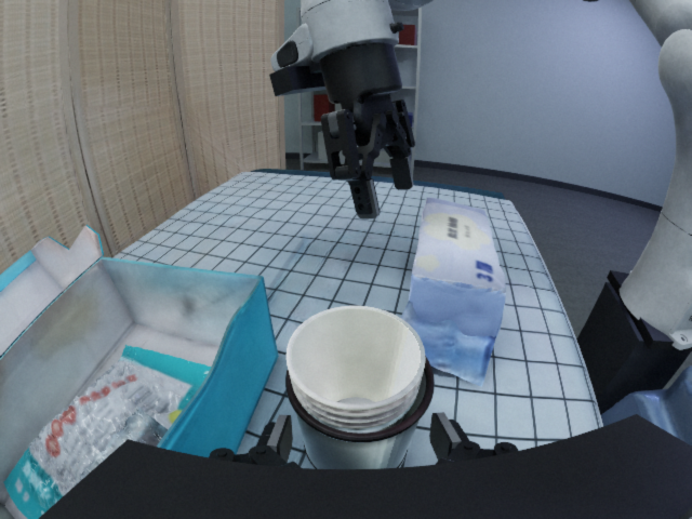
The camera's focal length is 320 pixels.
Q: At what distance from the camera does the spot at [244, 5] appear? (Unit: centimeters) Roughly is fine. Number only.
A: 92
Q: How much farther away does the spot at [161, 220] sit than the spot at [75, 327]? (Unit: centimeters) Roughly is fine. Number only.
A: 63
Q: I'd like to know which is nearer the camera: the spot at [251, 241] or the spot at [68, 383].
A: spot at [68, 383]
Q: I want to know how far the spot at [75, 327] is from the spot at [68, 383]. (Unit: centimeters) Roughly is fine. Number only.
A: 6
